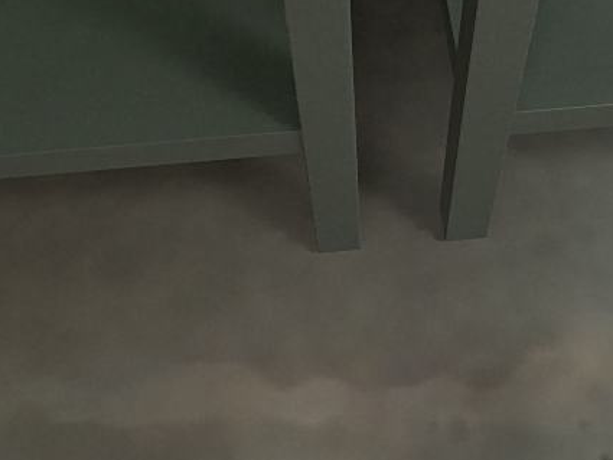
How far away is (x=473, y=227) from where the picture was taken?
73.3 centimetres

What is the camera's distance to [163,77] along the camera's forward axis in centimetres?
63.2

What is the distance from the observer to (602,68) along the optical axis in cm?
61.0

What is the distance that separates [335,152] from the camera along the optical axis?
2.038 ft

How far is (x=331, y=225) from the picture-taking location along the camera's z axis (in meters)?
0.716

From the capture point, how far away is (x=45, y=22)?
0.662 m

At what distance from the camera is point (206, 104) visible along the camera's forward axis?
619 millimetres

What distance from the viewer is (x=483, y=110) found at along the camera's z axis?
1.924 ft
